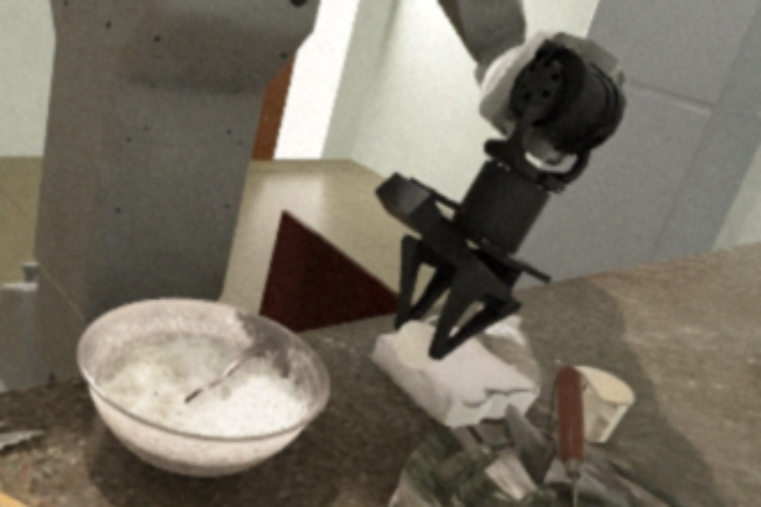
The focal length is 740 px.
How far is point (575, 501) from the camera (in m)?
0.46
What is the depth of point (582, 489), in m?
0.48
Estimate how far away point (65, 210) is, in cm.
81.6
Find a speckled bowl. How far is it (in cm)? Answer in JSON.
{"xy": [155, 445], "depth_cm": 47.6}
